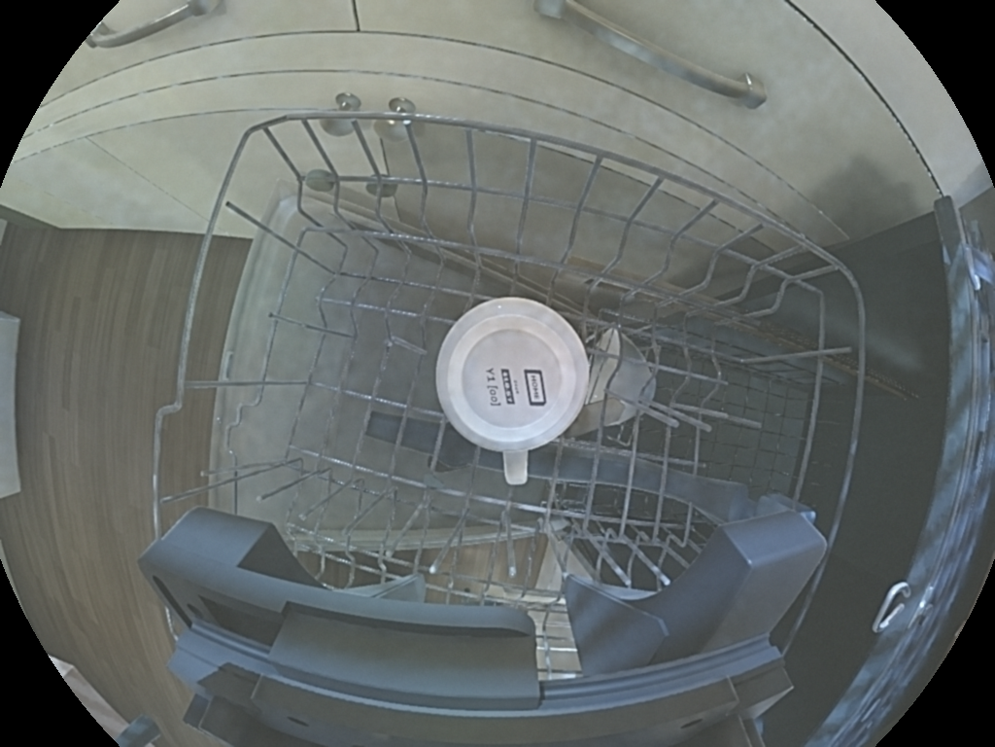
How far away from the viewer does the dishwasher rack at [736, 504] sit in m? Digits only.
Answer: 0.235
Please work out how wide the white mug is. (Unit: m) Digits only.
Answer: 0.084
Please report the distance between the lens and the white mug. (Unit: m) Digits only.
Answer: 0.197
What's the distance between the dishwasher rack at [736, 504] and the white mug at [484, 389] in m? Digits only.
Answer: 0.222
